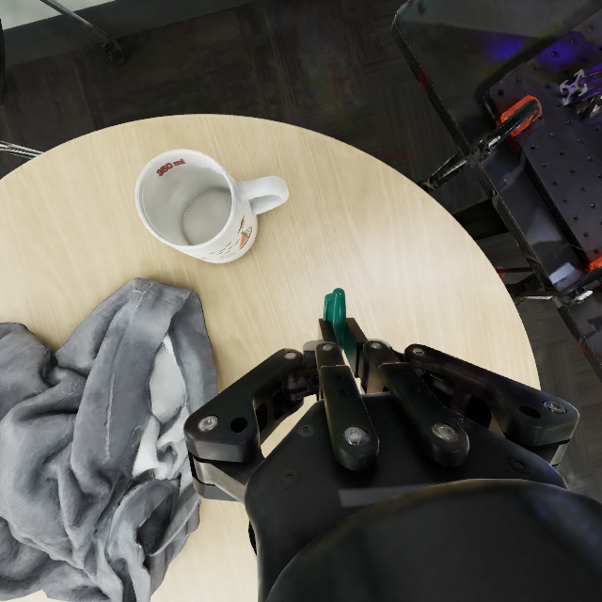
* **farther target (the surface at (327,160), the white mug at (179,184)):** the surface at (327,160)
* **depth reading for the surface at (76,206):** 32.6 centimeters
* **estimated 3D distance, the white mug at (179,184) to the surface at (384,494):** 31.9 centimeters
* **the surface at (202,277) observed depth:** 33.7 centimeters
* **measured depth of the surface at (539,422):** 8.0 centimeters
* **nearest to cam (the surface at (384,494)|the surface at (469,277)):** the surface at (384,494)
